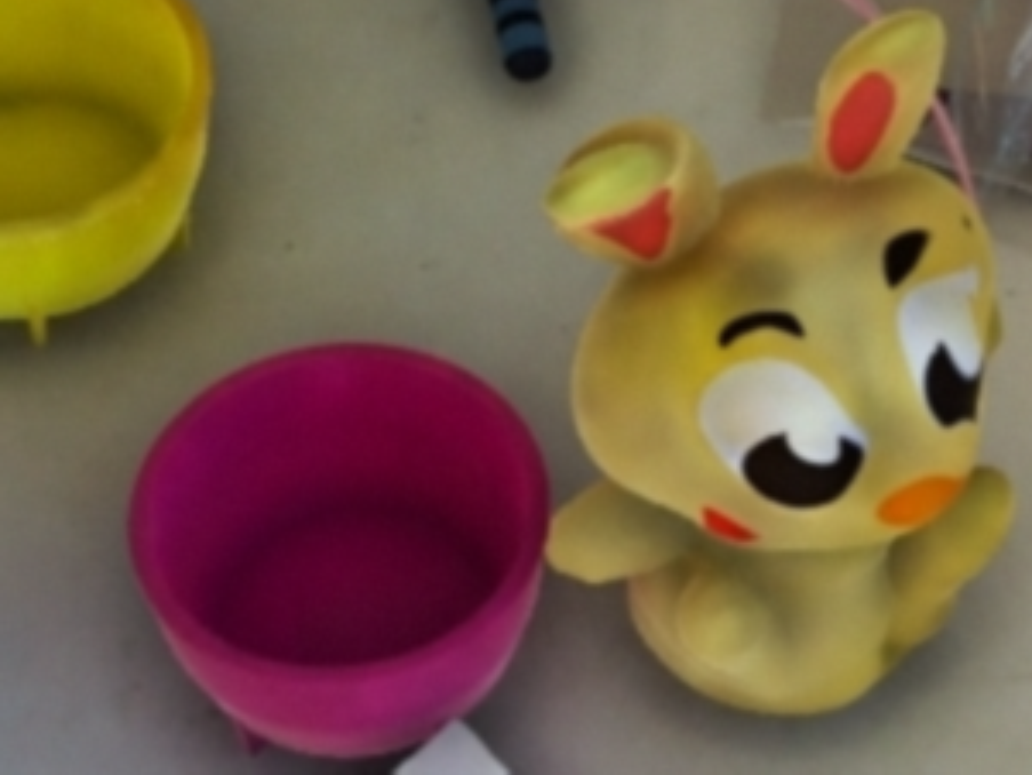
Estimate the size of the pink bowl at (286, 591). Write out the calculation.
True span: about 6.0 cm
Edges: (182, 664), (520, 417)
Apparent span = sqrt((520 - 182)^2 + (664 - 417)^2) = 419 px
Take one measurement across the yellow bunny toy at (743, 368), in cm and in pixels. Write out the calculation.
True span: about 5.6 cm
Edges: (572, 379), (990, 353)
Apparent span = sqrt((990 - 572)^2 + (379 - 353)^2) = 419 px
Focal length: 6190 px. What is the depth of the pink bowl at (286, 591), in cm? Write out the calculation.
Depth = focal length * true span / apparent span = 6190 * 6.0 / 419 = 88.6 cm
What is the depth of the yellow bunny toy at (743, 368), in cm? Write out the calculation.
Depth = focal length * true span / apparent span = 6190 * 5.6 / 419 = 82.7 cm
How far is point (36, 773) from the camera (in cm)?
88.7
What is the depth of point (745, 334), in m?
0.824
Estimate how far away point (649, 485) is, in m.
0.838
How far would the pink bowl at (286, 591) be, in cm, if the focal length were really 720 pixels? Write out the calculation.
Depth = focal length * true span / apparent span = 720 * 6.0 / 419 = 10.3 cm
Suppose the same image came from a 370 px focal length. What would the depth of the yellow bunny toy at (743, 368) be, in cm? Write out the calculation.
Depth = focal length * true span / apparent span = 370 * 5.6 / 419 = 4.9 cm
